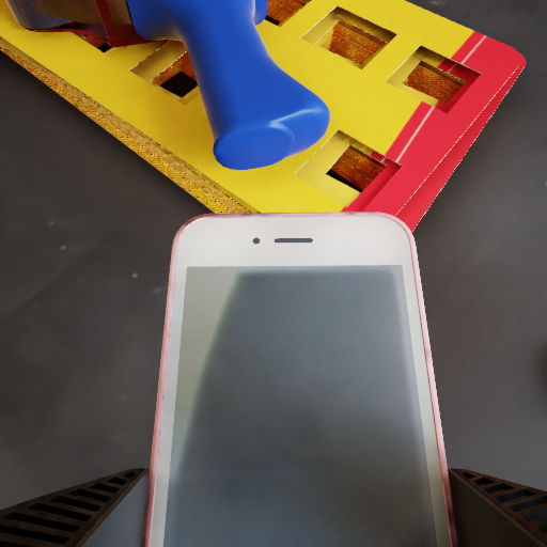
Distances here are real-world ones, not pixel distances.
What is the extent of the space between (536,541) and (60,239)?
228 millimetres

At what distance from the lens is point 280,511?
0.11 metres

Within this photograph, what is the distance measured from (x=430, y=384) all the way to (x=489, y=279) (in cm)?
13.1

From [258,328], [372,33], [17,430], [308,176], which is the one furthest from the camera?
[372,33]

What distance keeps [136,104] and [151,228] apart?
6.3 cm

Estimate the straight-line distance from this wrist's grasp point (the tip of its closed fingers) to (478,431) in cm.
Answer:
10.9

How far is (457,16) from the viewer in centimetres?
33.4

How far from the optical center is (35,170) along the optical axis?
0.27 metres

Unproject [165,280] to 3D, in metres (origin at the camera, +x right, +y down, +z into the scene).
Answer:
(-0.050, 0.003, 0.236)

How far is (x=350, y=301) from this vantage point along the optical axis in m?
0.14

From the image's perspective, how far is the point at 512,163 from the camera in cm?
27.2

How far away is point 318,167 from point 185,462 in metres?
0.16

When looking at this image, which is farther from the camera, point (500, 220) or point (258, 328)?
point (500, 220)

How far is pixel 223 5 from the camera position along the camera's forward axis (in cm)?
22.7

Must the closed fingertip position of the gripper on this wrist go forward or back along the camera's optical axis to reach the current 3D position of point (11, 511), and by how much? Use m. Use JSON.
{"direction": "back", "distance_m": 0.033}

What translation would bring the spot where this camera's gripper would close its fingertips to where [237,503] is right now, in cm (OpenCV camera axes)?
(-1.4, -0.8, -1.1)

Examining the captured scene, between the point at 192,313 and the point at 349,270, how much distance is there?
4.4 centimetres

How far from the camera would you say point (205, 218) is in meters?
0.15

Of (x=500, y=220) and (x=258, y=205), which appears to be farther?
(x=500, y=220)

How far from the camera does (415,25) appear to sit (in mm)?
278

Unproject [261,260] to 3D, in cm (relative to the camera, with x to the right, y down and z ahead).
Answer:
(-0.3, -0.4, 14.1)

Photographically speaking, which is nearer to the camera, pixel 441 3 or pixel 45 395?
pixel 45 395

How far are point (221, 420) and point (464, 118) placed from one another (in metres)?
0.20

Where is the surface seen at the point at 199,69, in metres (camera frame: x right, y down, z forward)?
(-0.032, -0.087, 0.218)

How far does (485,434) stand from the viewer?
0.665ft

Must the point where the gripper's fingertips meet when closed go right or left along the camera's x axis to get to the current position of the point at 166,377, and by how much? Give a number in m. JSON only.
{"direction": "left", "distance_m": 0.033}

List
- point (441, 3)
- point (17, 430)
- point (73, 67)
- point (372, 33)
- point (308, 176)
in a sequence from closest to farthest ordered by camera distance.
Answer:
point (17, 430), point (308, 176), point (73, 67), point (372, 33), point (441, 3)
